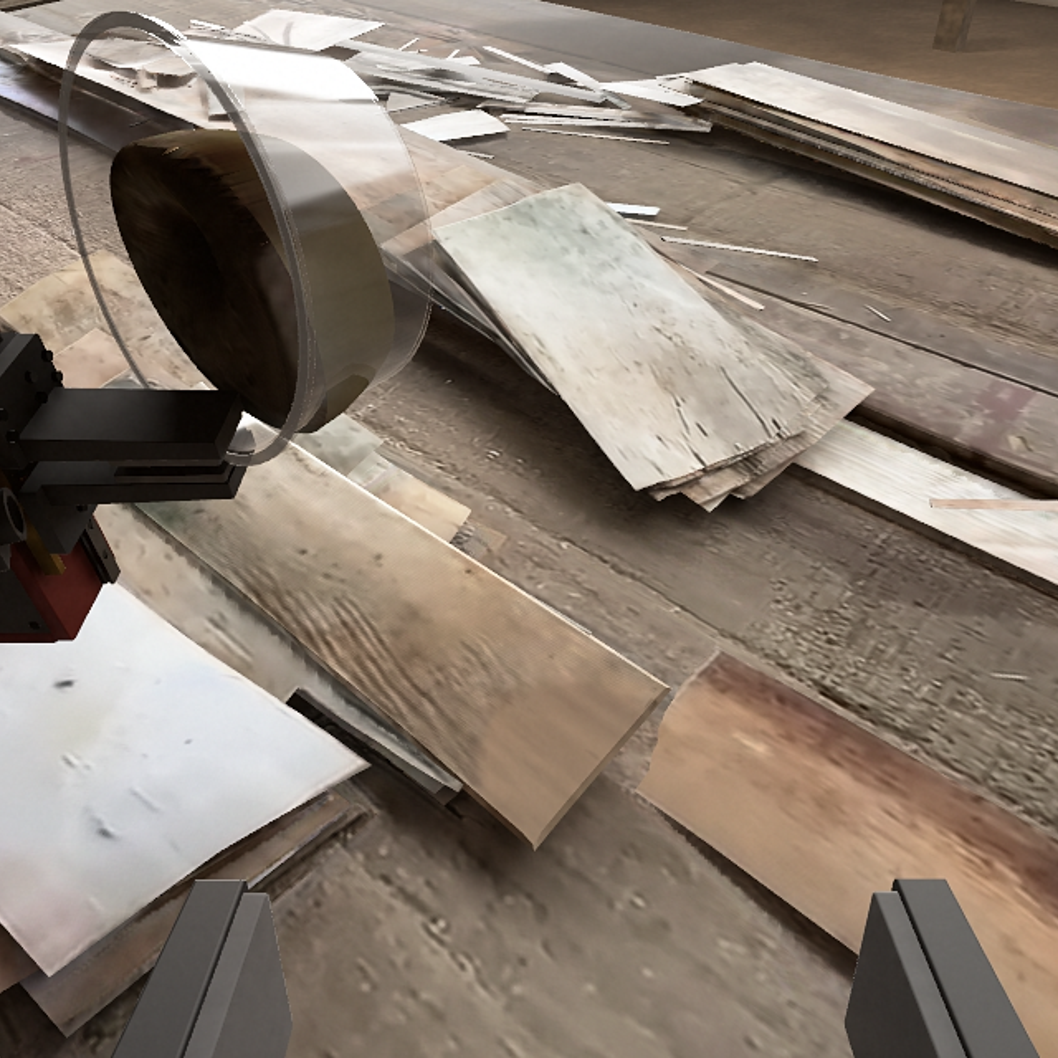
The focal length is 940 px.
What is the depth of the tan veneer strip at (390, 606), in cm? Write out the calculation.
Actual size: about 9.9 cm
Edge pixels: (332, 674), (446, 541)
Apparent size = sqrt((446 - 332)^2 + (674 - 541)^2) = 175 px
Depth = focal length * actual size / apparent size = 940 * 9.9 / 175 = 53.2 cm
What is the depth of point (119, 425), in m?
0.294
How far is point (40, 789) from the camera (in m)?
0.433
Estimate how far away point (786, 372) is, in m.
0.654
